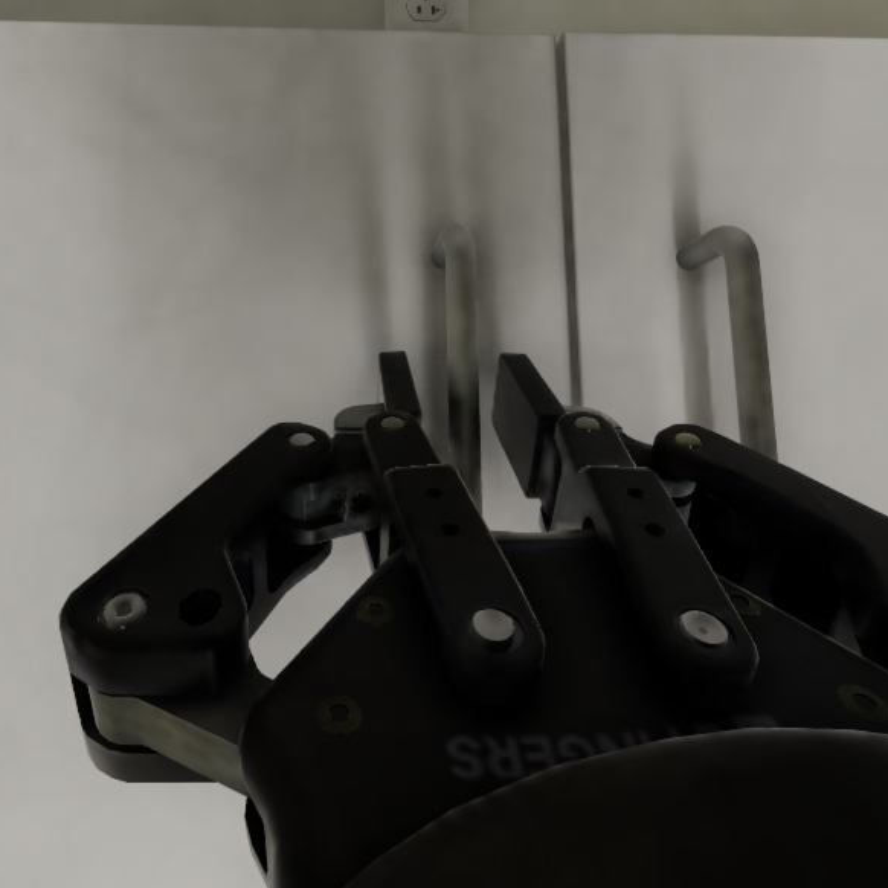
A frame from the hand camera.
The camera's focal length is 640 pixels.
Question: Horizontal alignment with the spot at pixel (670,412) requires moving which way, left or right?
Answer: Right, judging by the image.

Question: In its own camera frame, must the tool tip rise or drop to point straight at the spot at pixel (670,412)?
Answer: Nudge it down.

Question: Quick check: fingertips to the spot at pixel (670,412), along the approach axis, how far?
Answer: 0.8 centimeters or so.

